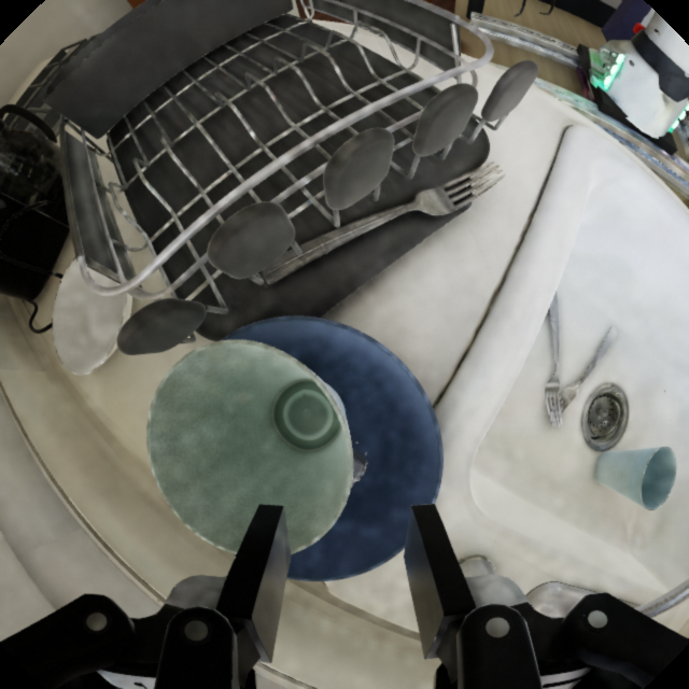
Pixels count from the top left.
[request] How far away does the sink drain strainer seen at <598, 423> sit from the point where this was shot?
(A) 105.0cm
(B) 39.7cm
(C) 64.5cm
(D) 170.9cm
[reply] B
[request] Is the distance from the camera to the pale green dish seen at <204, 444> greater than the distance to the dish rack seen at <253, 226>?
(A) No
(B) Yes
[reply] B
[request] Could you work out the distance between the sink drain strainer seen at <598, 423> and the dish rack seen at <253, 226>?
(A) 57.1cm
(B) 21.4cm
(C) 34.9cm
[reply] A
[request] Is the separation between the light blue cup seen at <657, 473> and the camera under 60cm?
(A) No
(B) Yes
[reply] B
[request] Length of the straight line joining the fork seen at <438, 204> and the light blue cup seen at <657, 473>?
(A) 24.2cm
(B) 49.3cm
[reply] B
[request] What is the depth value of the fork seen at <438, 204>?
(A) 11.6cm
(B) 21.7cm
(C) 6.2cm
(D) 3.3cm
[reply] B
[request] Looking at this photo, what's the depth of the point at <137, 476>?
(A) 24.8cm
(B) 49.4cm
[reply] A
